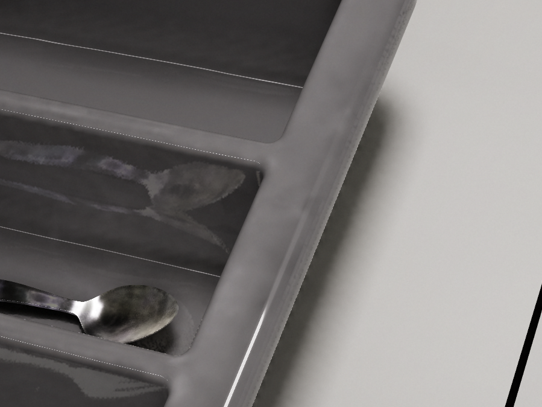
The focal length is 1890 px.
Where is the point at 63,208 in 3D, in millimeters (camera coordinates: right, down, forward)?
(-110, 3, 1001)

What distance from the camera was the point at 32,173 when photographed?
991 millimetres

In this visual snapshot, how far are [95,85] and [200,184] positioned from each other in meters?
0.161

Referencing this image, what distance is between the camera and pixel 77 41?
1082 mm

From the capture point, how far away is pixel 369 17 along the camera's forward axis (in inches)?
37.46

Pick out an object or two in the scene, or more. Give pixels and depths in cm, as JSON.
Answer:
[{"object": "spoon", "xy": [112, 317], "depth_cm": 98.6}]

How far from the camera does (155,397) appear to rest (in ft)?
2.833

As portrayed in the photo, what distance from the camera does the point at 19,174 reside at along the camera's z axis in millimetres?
996

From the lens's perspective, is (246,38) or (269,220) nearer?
(269,220)

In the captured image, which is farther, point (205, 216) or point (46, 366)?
point (205, 216)

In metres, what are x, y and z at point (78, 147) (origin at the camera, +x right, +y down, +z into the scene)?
(-0.098, -0.028, 0.957)

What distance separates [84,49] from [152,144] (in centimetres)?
16.8

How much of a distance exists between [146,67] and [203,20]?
0.050 meters

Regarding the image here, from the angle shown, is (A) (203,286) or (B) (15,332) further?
(A) (203,286)

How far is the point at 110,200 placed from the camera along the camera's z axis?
98.3cm

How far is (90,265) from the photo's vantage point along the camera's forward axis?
100.2 centimetres

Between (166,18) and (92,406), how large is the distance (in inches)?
10.04

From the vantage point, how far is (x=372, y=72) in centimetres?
93.3
